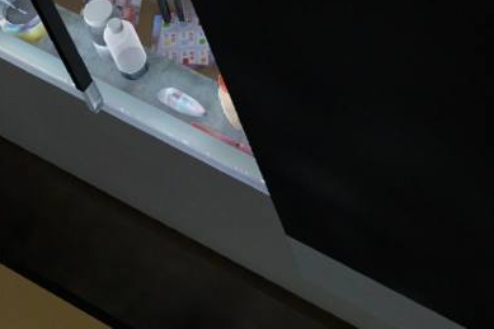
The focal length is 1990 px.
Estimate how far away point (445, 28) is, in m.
2.370
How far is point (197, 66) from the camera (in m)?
3.934
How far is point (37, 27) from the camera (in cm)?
382.1
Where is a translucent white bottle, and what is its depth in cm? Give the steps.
Pixel: (126, 60)
Opposite edges: (113, 57), (141, 44)
Size in pixels = sqrt((141 - 113)**2 + (57 - 44)**2) = 31 px
True size ~ 5.7 cm
Depth = focal length * true size / size in pixels = 1990 * 5.7 / 31 = 365.9 cm
